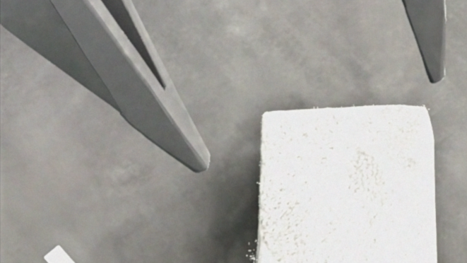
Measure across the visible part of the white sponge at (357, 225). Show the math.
Physical span ≈ 5.9 cm
Endpoints: (258, 225), (435, 225)
Span in pixels = 435 − 258 = 177 px
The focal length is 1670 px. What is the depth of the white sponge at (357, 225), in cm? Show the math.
Distance from the camera = focal length × physical span ÷ span in pixels = 1670 × 5.9 ÷ 177 = 55.7 cm
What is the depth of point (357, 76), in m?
0.611
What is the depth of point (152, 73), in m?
0.473
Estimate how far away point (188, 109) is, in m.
0.614
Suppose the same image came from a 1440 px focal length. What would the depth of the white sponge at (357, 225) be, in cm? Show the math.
Distance from the camera = focal length × physical span ÷ span in pixels = 1440 × 5.9 ÷ 177 = 48.0 cm
